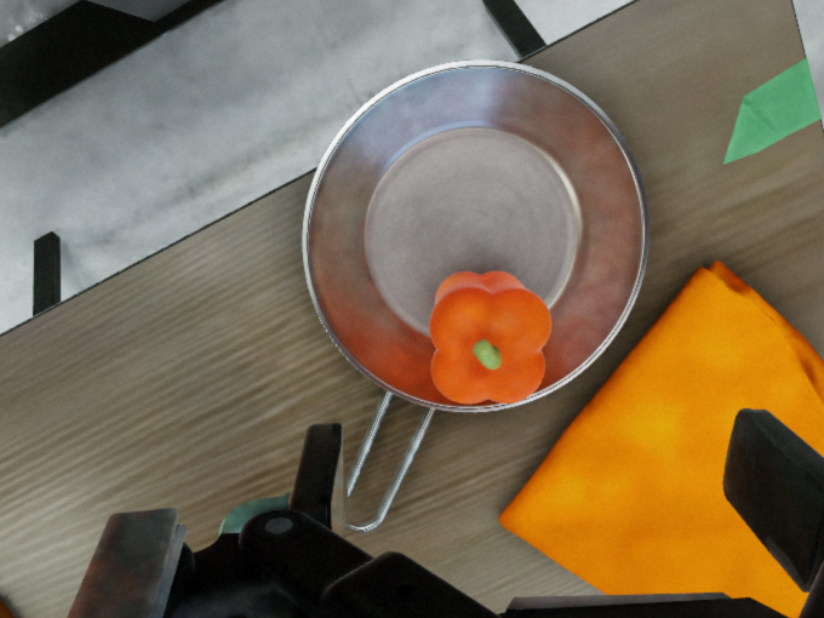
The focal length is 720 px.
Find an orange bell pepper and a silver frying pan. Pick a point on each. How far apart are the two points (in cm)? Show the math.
Orange bell pepper: at (467, 361), depth ≈ 26.4 cm
Silver frying pan: at (404, 195), depth ≈ 29.5 cm
Difference in the image plane ≈ 7.4 cm
Depth difference = 29.5 - 26.4 = 3.1 cm
Straight-line distance = √(difference in the image plane² + depth difference²) = √(7.4² + 3.1²) = 8.0 cm
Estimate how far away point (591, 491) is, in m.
0.34
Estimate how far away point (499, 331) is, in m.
0.26
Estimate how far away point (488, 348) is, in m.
0.24
